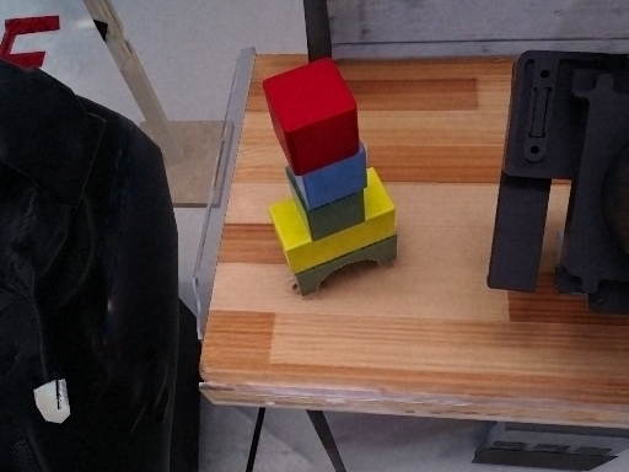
Query: Of the green block at [322, 228] and the red block at [318, 107], which lies nearer to the camera?
Result: That would be the red block.
Query: I'd like the distance from the camera to the blue block at [317, 187].
Result: 259 millimeters, roughly.
Query: What depth does the camera see the spot at pixel [444, 91] at?
Result: Roughly 413 millimeters from the viewpoint.
